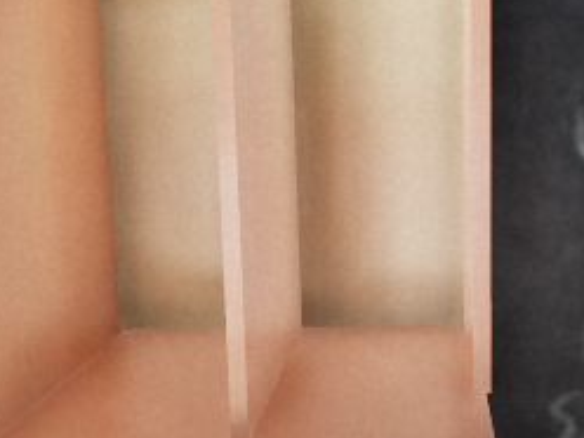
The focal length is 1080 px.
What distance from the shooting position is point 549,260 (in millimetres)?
180

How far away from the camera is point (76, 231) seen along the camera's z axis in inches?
6.56

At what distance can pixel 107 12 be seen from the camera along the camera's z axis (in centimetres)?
18.1

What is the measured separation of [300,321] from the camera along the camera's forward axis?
18.1 centimetres

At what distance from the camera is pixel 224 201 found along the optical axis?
4.78 inches

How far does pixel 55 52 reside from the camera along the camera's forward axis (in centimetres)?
16.0

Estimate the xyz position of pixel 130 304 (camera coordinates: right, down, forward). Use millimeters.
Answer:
(-27, 15, 187)

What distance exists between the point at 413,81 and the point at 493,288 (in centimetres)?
3.8

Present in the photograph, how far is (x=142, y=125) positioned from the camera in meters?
0.182

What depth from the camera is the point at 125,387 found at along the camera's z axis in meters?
0.151

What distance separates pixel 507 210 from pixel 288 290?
0.041 meters

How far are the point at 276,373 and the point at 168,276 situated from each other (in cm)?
4.2

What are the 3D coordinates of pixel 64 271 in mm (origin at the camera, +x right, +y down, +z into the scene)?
(-32, 8, 161)

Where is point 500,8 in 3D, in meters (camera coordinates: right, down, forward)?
(0.034, -0.034, 0.176)

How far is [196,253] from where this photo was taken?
0.604 feet
